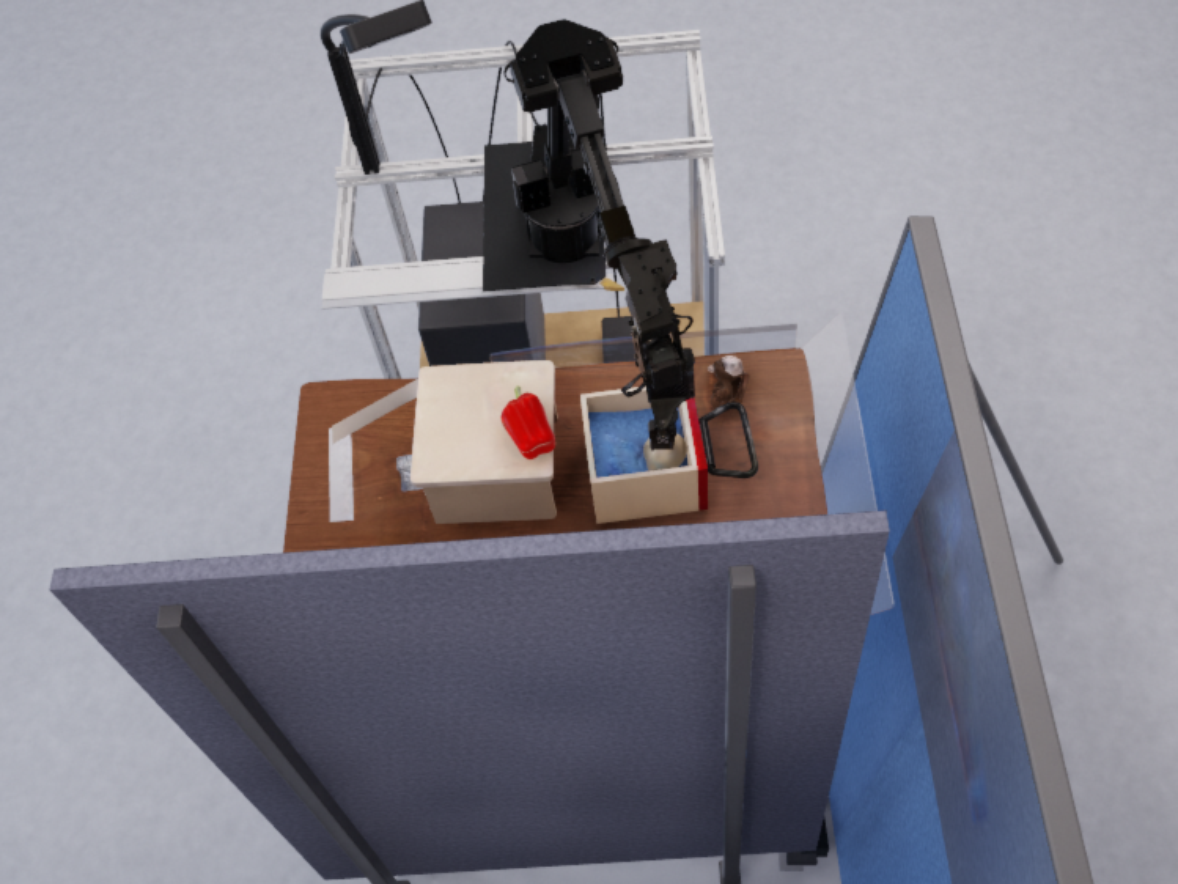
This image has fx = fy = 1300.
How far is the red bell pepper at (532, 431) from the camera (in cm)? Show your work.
True span ≈ 6.5 cm
Endpoints: (513, 399), (545, 452)
Span in the image = √((545 − 513)² + (452 − 399)²) = 62 px
Depth = focal length × true span ÷ span in the image = 1300 × 6.5 ÷ 62 = 136.3 cm
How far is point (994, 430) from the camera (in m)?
1.808
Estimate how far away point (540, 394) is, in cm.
140.9
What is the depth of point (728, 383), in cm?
150.2
